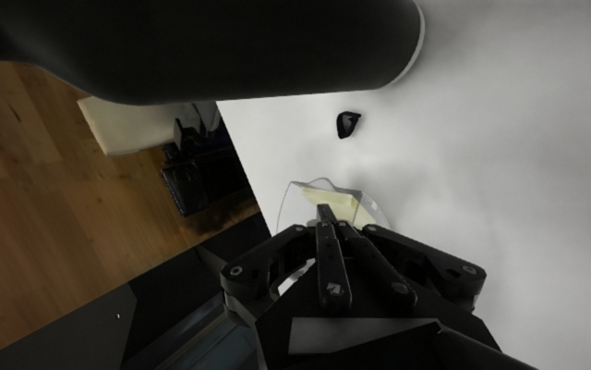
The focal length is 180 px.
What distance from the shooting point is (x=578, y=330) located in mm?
152

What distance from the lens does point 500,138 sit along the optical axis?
0.145 meters

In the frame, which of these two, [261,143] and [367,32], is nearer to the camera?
[367,32]

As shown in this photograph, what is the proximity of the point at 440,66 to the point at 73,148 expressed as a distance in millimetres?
2071

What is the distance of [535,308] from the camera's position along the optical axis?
0.167m

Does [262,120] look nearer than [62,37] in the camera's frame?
No

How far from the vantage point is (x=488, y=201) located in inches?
6.45

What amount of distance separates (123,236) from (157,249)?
0.253 metres

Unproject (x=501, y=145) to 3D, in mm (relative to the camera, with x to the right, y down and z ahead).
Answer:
(170, -32, 146)

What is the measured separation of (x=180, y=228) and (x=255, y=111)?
1.654 m

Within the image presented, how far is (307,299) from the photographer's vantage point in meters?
0.072

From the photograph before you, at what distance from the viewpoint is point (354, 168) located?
0.253 m

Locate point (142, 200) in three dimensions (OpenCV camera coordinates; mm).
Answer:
(-1269, 126, 1476)

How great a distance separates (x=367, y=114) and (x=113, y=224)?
1904 millimetres

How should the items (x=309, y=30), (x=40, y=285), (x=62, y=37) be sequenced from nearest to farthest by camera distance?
(x=62, y=37)
(x=309, y=30)
(x=40, y=285)

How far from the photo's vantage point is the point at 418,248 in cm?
9.9

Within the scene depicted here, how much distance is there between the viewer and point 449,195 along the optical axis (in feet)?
0.604
